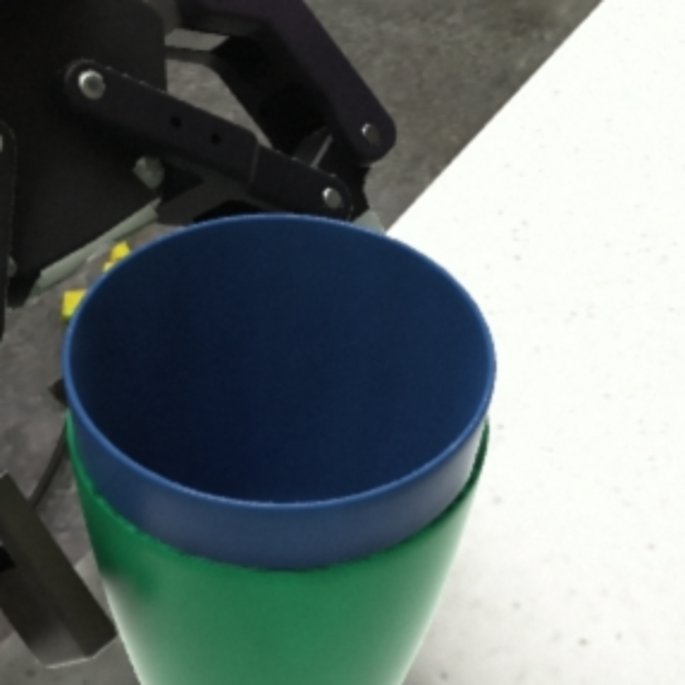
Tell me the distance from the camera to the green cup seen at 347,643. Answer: approx. 14.3 inches
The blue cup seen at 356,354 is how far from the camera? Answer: approx. 15.9 inches
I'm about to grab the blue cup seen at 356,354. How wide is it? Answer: approx. 3.1 inches
